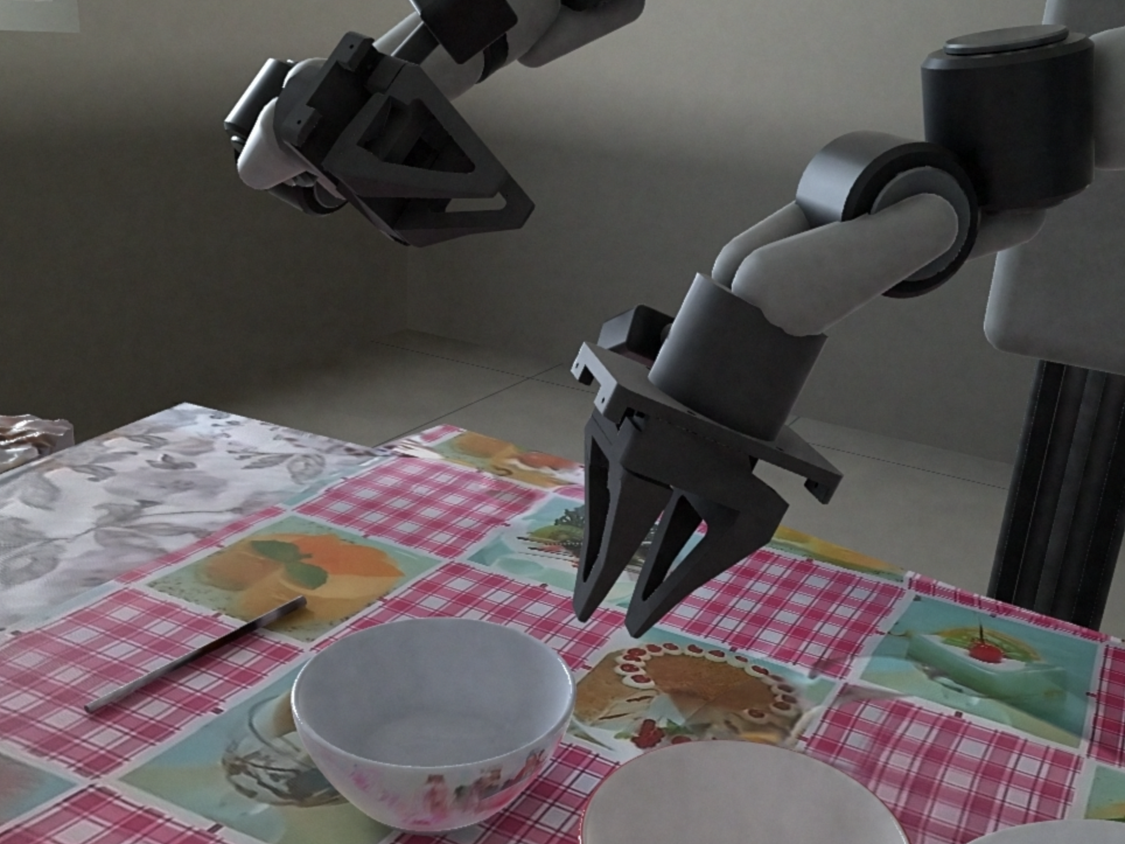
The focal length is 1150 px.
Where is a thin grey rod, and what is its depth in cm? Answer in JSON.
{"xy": [235, 636], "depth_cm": 58.5}
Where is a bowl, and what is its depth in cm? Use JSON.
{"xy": [400, 698], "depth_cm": 51.9}
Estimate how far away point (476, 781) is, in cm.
43.1
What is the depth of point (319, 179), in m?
0.689
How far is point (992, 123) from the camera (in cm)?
42.0
